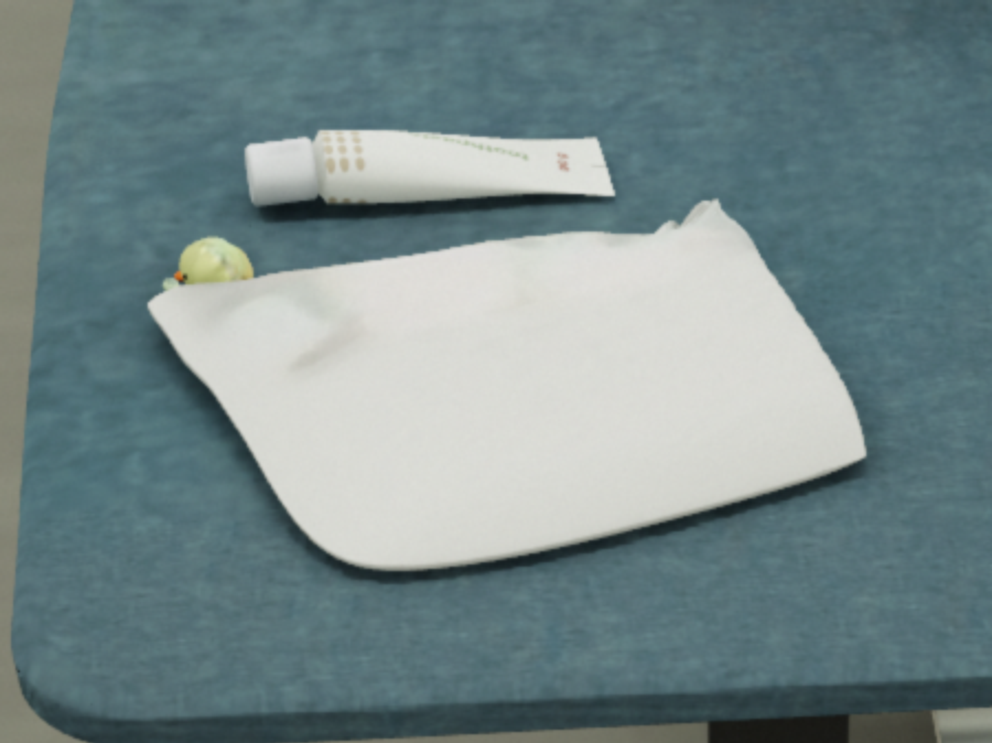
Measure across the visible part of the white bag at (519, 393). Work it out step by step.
True span: about 27.9 cm
Endpoints: (242, 438), (819, 345)
Span in pixels = sqrt((819 - 242)^2 + (438 - 345)^2) = 584 px
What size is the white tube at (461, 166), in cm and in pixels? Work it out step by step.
True span: about 15.3 cm
Endpoints: (315, 166), (606, 166)
Span in pixels = 606 - 315 = 291 px
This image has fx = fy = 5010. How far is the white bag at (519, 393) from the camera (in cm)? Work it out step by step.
Depth = focal length * true span / span in pixels = 5010 * 27.9 / 584 = 239.3 cm
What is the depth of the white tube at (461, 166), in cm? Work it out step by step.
Depth = focal length * true span / span in pixels = 5010 * 15.3 / 291 = 263.4 cm
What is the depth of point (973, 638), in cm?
226.7
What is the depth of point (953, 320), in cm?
246.7
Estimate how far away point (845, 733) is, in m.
2.475
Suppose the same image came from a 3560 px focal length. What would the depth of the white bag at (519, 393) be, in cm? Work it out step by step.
Depth = focal length * true span / span in pixels = 3560 * 27.9 / 584 = 170.1 cm
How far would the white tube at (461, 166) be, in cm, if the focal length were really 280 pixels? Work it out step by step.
Depth = focal length * true span / span in pixels = 280 * 15.3 / 291 = 14.7 cm
